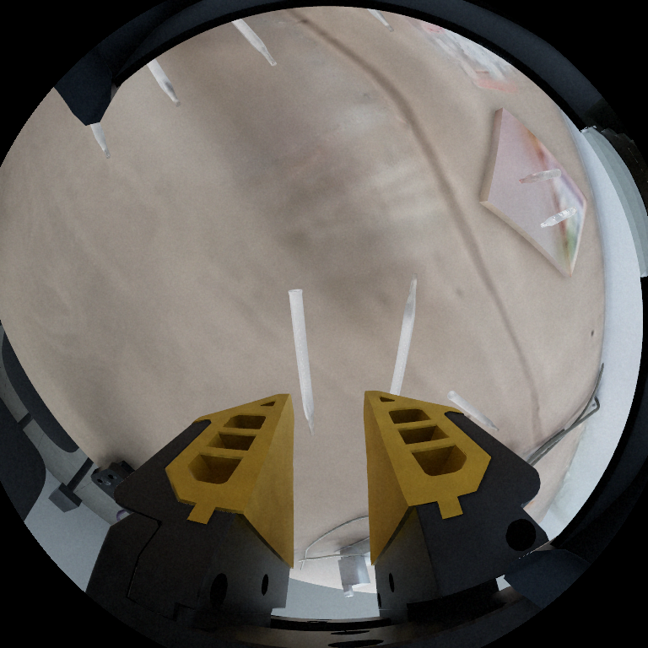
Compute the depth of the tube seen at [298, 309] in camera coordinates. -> 5.1 inches.
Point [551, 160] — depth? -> 4.3 inches.
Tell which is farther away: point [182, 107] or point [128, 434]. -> Point [128, 434].
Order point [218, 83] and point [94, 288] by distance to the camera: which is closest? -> Point [218, 83].
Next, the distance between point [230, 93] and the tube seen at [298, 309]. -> 5.4 inches.
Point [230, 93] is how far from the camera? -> 3.6 inches.
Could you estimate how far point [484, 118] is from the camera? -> 4.2 inches.
